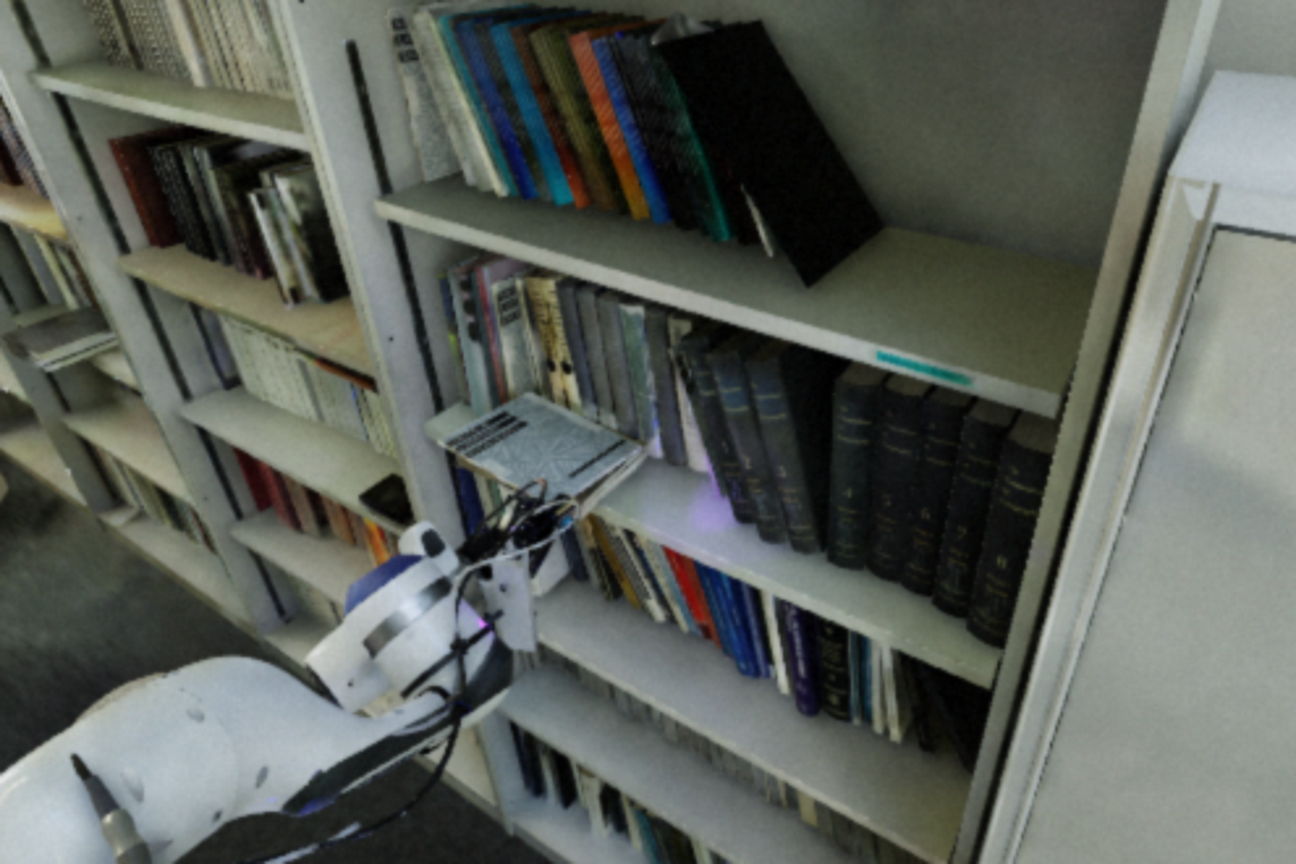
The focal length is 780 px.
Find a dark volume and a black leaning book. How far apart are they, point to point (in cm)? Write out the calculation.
Dark volume: at (917, 558), depth ≈ 95.2 cm
Black leaning book: at (826, 226), depth ≈ 92.5 cm
Offset across the image ≈ 41.8 cm
Depth offset = 95.2 - 92.5 = 2.7 cm
Distance = sqrt(offset across the image^2 + depth offset^2) = sqrt(41.8^2 + 2.7^2) = 41.9 cm
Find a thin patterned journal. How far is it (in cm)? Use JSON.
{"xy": [551, 446], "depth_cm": 114.8}
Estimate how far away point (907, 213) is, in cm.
101.4
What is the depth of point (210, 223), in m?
1.633
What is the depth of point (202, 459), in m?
1.997
